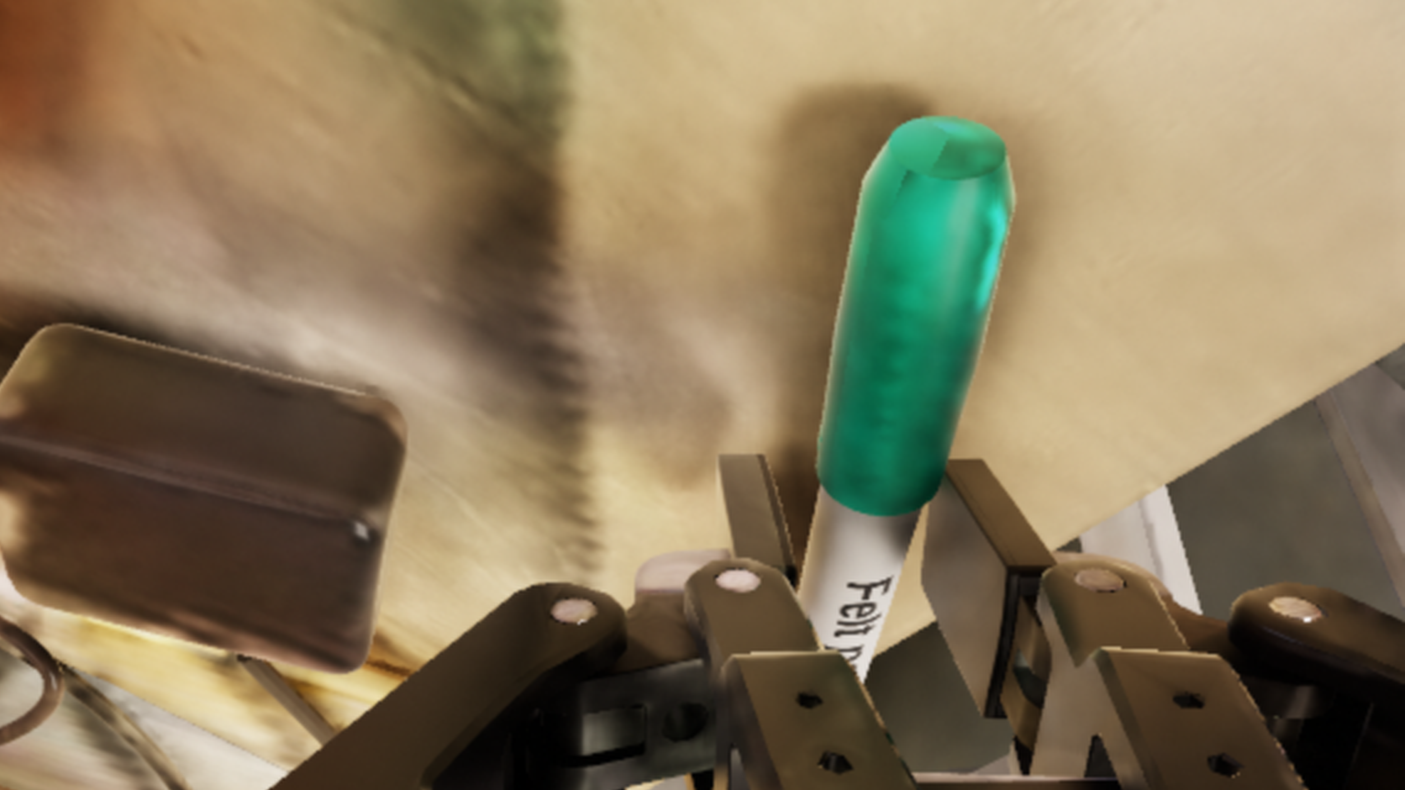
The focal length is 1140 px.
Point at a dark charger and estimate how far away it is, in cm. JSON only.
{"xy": [280, 507], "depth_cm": 15.7}
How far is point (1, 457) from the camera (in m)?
0.157
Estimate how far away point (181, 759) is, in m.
0.248
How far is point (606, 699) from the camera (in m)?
0.119
